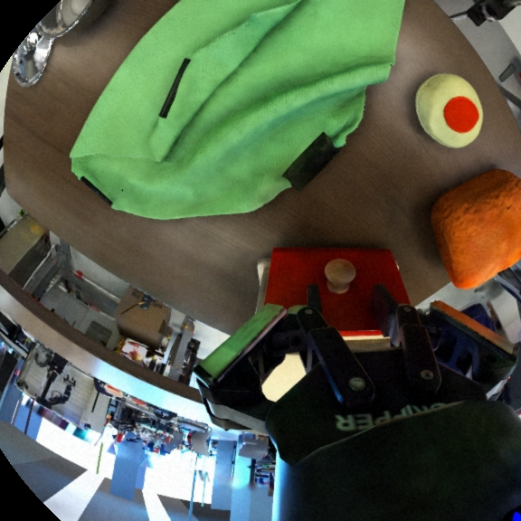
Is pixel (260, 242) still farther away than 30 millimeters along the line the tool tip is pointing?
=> yes
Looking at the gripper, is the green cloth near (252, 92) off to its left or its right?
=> Left, no doubt.
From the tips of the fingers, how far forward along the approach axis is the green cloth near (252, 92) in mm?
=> It's 15 millimeters.
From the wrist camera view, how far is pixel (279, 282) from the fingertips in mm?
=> 53 millimeters.
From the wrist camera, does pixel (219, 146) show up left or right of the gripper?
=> The answer is left.
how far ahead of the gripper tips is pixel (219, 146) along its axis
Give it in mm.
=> Around 14 millimeters forward.
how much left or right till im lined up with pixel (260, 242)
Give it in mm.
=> 71 millimeters left, approximately.
